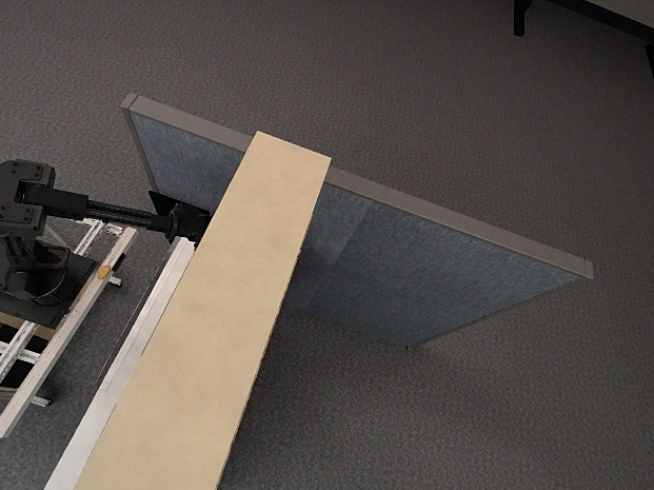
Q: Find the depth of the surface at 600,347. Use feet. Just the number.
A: 5.8
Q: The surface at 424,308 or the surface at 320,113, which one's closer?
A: surface at 424,308
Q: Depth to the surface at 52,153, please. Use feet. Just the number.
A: 5.1
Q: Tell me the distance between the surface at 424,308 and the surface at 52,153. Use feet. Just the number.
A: 5.7
